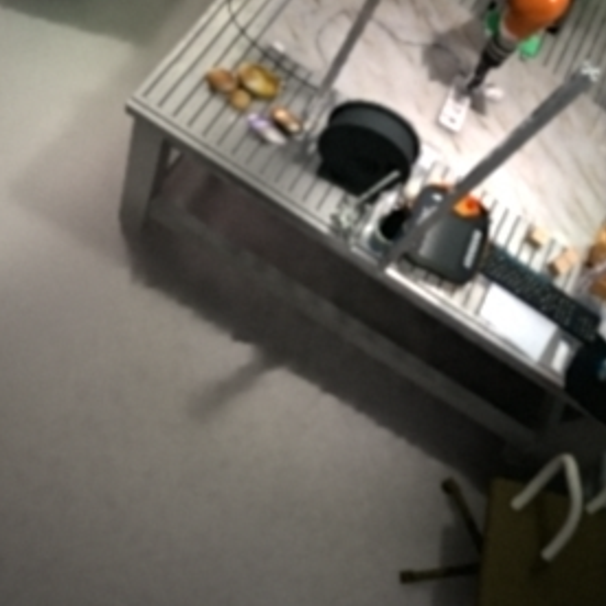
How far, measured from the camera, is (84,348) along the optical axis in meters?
2.42

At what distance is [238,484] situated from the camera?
242.5cm

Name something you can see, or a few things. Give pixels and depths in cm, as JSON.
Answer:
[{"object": "black keyboard", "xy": [530, 282], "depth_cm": 207.3}]

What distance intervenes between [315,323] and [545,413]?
0.93 metres

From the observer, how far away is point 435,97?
2215mm

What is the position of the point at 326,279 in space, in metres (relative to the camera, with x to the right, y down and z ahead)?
(0.091, -0.089, 2.751)

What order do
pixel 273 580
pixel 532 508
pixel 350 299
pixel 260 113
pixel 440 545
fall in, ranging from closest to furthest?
pixel 260 113 < pixel 532 508 < pixel 273 580 < pixel 440 545 < pixel 350 299

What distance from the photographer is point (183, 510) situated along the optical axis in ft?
7.72

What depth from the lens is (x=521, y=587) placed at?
2.12 meters

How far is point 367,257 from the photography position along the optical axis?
1967mm

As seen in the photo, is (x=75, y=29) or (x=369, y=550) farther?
(x=75, y=29)

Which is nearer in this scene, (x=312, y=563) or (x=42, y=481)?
(x=42, y=481)

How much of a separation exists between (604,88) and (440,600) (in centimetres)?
190.3

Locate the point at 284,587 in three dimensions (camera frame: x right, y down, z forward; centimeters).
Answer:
(-5.7, 92.0, 236.6)

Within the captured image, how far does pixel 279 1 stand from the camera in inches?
84.74

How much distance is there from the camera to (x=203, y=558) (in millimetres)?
2325

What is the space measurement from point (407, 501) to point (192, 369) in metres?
0.90

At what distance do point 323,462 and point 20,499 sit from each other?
3.128ft
